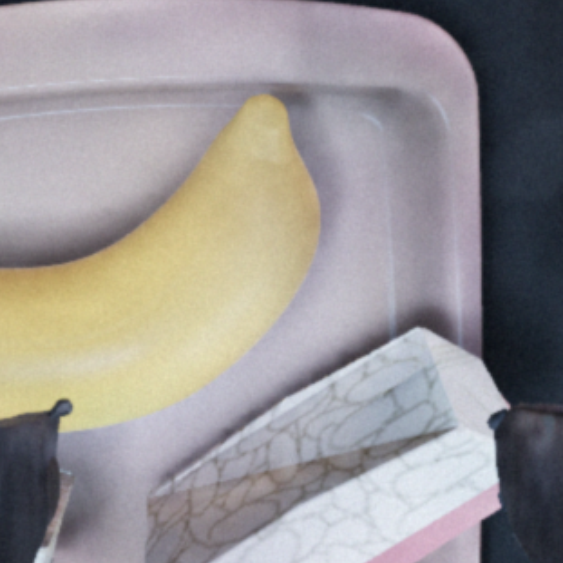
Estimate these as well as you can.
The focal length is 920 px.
Could you check if the yellow banana toy located at (24, 346) is closer to the camera than 10 centimetres? Answer yes or no.
Answer: No.
How far away does the point at (162, 60) sit from the point where this was shot?
Answer: About 17.9 centimetres.
Distance between the yellow banana toy located at (24, 346) and the point at (451, 274) please
Answer: About 8.7 centimetres.
So how far away from us is the point at (480, 455) in this picture?
Answer: About 16.4 centimetres.
the depth at the point at (533, 73)?
Answer: About 19.5 centimetres.
Find the depth of the point at (451, 274).
Answer: About 19.2 centimetres.
